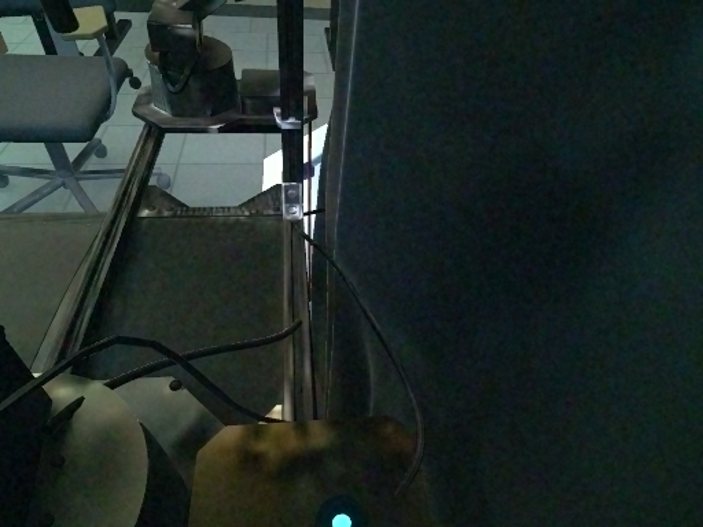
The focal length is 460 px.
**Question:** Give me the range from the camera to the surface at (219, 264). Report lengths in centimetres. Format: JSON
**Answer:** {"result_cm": 43.4}

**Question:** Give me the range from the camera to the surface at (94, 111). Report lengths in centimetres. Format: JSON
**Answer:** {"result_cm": 127.5}

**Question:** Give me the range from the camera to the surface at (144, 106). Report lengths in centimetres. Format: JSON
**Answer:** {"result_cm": 58.4}

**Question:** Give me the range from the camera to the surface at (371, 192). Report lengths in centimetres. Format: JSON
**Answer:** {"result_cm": 37.4}

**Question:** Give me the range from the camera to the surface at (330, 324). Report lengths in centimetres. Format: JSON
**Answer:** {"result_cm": 67.7}

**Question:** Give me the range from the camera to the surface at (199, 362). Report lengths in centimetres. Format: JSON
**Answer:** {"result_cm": 35.7}

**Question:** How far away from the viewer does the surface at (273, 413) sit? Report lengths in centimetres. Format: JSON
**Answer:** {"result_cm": 31.1}

